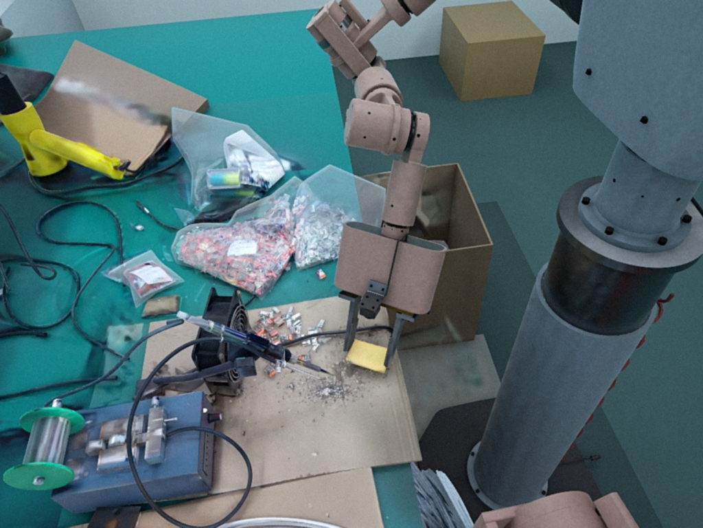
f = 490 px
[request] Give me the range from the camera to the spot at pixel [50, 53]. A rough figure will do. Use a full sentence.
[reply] The spot at pixel [50, 53] appears at a camera distance of 167 centimeters.
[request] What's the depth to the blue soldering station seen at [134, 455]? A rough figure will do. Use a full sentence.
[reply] From the lens, the blue soldering station seen at [134, 455] is about 61 centimeters away.
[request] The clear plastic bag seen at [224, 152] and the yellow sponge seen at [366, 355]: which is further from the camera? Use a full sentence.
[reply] Of the clear plastic bag seen at [224, 152] and the yellow sponge seen at [366, 355], the one farther from the camera is the clear plastic bag.
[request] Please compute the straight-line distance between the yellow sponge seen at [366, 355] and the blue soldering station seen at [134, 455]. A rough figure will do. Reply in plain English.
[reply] Straight-line distance, the yellow sponge seen at [366, 355] to the blue soldering station seen at [134, 455]: 34 centimeters.
